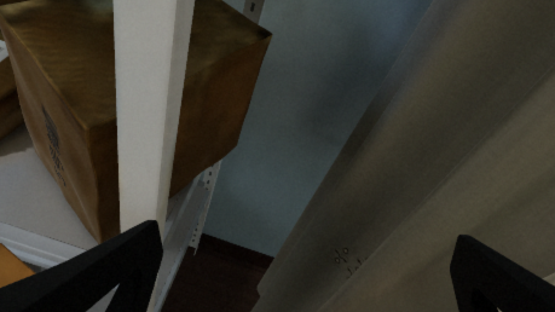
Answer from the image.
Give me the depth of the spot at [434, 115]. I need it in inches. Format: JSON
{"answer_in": 19.1}
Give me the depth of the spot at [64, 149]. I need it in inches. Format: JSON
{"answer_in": 17.4}
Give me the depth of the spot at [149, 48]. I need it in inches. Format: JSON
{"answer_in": 9.2}
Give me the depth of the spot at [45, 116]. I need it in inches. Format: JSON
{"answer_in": 17.7}
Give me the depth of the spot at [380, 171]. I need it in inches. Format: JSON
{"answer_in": 23.1}
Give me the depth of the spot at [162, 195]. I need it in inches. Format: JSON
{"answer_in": 14.5}
